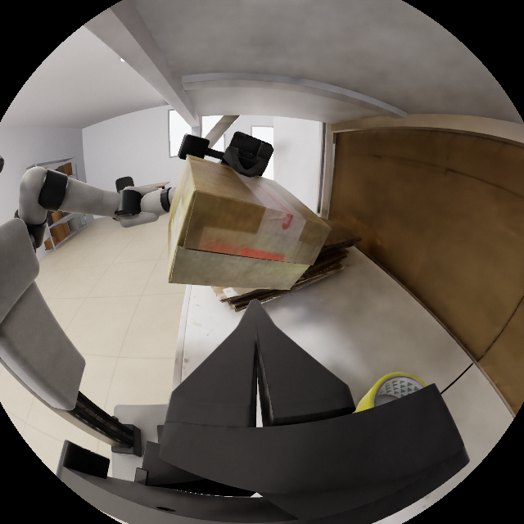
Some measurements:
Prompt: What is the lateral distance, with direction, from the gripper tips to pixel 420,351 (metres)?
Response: Just about 0.278 meters right.

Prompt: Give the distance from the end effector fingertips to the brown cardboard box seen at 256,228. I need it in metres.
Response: I estimate 0.073 meters.

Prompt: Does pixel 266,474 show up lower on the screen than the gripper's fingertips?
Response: Yes.

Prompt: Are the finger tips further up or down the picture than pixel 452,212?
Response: In the picture, the finger tips appear further down.

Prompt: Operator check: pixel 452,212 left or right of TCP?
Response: Right.

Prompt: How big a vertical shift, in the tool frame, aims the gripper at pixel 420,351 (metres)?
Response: Pixel 420,351 is 0.180 meters down.

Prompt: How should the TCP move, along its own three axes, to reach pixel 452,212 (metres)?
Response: It's 0.390 meters right, 0.030 meters up and 0.179 meters forward.

